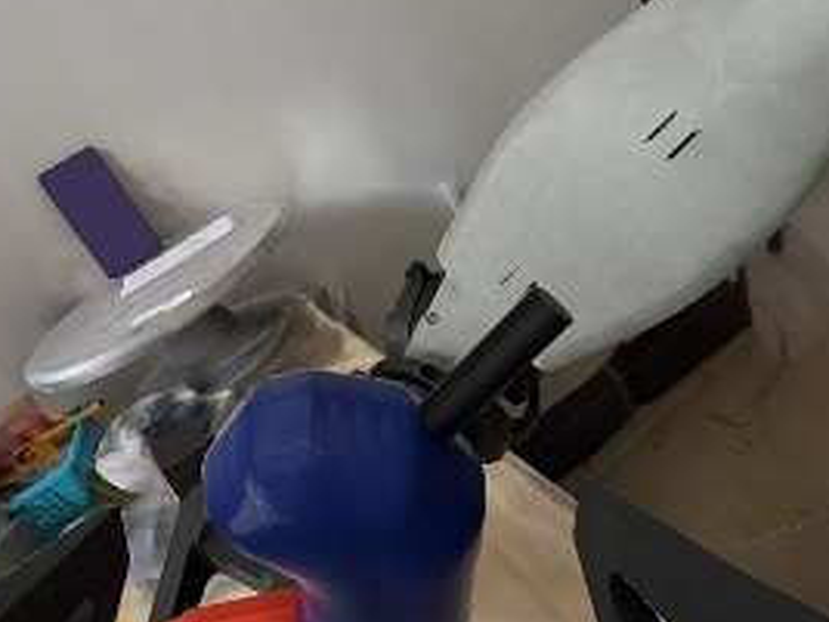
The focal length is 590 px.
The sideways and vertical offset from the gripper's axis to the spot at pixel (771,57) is 4.9 inches right and 3.0 inches up.
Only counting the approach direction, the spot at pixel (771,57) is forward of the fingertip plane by 3.8 inches.
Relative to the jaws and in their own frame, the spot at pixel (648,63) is 3.8 inches right, 2.9 inches up and 4.6 inches forward.
